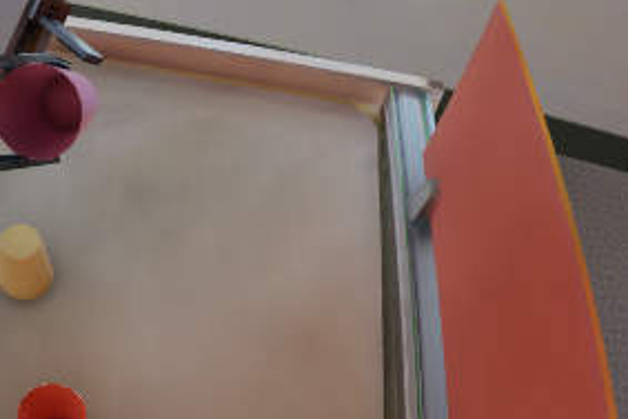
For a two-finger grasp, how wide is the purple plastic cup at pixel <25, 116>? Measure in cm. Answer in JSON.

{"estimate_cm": 8.0}

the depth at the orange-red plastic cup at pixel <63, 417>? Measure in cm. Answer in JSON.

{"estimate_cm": 76.9}

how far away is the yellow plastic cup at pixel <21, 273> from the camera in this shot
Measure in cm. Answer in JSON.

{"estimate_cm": 84.4}

